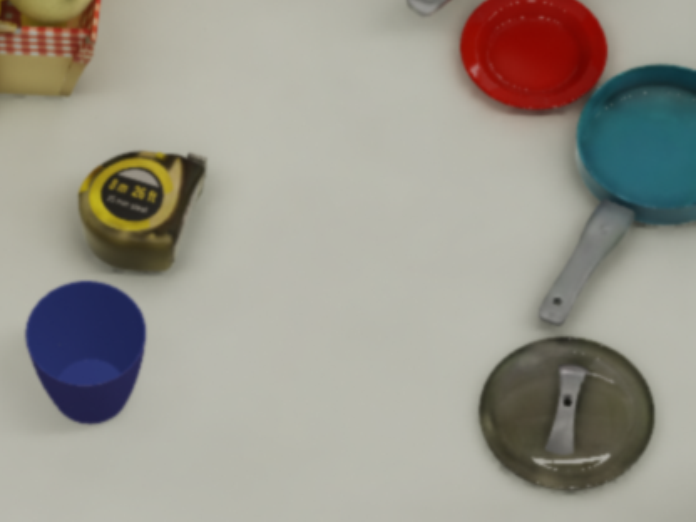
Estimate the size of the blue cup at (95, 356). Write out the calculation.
True span ≈ 9.1 cm
Edge pixels: (60, 286), (122, 408)
Span in pixels = √((122 − 60)² + (408 − 286)²) = 137 px
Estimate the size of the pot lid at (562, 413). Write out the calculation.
True span ≈ 11.4 cm
Edge pixels: (478, 413), (654, 413)
Span in pixels = 654 − 478 = 176 px
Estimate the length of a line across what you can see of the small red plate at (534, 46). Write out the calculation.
True span ≈ 9.9 cm
Edge pixels: (460, 48), (607, 48)
Span in pixels = 607 − 460 = 147 px
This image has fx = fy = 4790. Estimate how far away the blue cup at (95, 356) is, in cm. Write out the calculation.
Depth = focal length × true span / span in pixels = 4790 × 9.1 / 137 = 318.2 cm
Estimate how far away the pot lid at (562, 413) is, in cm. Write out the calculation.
Depth = focal length × true span / span in pixels = 4790 × 11.4 / 176 = 310.3 cm
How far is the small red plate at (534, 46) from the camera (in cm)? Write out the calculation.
Depth = focal length × true span / span in pixels = 4790 × 9.9 / 147 = 322.6 cm
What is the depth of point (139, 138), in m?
3.247
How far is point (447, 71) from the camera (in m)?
3.263
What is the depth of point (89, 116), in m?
3.258
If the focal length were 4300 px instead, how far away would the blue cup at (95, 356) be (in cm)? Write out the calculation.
Depth = focal length × true span / span in pixels = 4300 × 9.1 / 137 = 285.6 cm
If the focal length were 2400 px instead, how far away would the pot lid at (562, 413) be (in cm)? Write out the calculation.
Depth = focal length × true span / span in pixels = 2400 × 11.4 / 176 = 155.5 cm
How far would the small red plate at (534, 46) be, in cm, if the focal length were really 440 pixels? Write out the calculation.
Depth = focal length × true span / span in pixels = 440 × 9.9 / 147 = 29.6 cm
